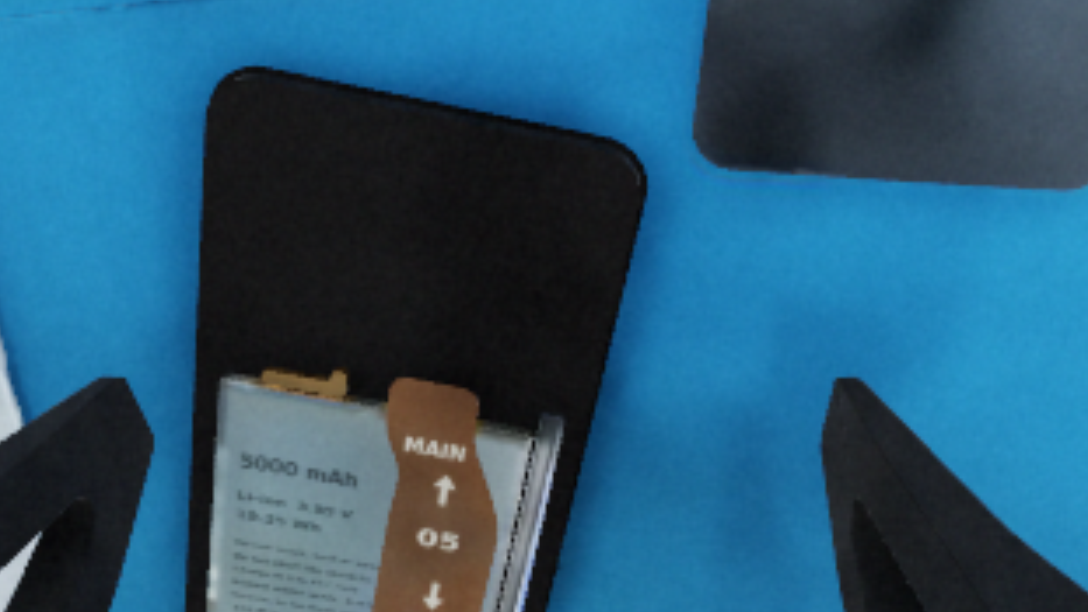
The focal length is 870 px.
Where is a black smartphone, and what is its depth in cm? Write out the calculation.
Position in the image: (418, 449)
Edge pixels: (192, 406), (576, 485)
Size in pixels = sqrt((576 - 192)^2 + (485 - 406)^2) = 392 px
Real size: about 7.3 cm
Distance from the camera = focal length * real size / size in pixels = 870 * 7.3 / 392 = 16.2 cm
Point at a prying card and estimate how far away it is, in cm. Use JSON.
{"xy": [946, 43], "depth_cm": 13.9}
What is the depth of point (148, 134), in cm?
15.0
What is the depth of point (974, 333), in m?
0.160
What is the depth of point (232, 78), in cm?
14.4
